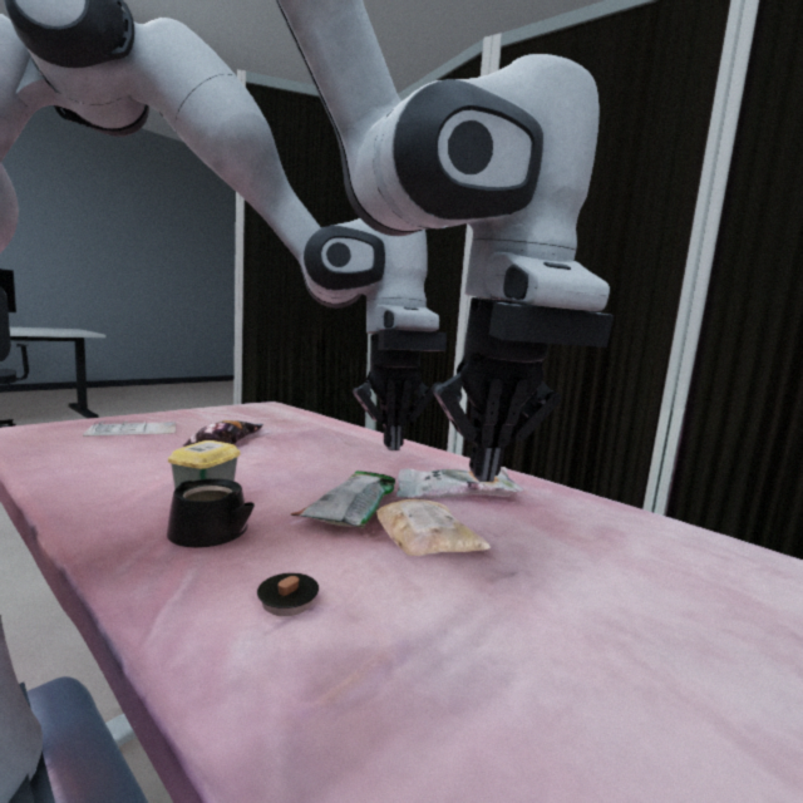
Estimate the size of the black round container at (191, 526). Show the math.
True size ~ 9.3 cm
Edges: (170, 508), (248, 519)
Size in pixels = sqrt((248 - 170)**2 + (519 - 508)**2) = 79 px
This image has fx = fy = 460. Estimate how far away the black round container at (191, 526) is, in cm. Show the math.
Distance from the camera = focal length * true size / size in pixels = 460 * 9.3 / 79 = 54.2 cm
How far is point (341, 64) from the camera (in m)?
0.375
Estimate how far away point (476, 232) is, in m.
0.390
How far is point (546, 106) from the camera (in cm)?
33.3
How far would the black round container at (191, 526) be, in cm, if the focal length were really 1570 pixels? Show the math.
Distance from the camera = focal length * true size / size in pixels = 1570 * 9.3 / 79 = 184.8 cm
